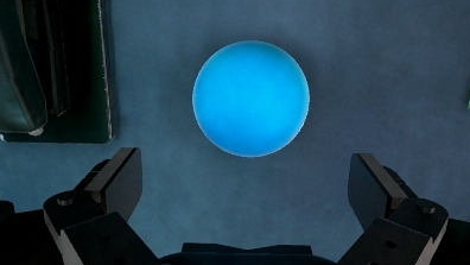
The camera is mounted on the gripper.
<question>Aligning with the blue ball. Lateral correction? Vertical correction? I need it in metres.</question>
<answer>Just 0.002 m right and 0.032 m up.</answer>
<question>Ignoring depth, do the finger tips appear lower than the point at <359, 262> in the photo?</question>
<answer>No.</answer>
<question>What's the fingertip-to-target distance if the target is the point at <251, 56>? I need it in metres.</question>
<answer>Distance is 0.053 m.</answer>
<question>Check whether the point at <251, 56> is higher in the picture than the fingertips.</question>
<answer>Yes.</answer>
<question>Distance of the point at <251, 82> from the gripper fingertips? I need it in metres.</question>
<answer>0.038 m from the fingertips.</answer>
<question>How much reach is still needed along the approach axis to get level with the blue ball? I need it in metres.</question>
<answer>Close to 0.023 m.</answer>
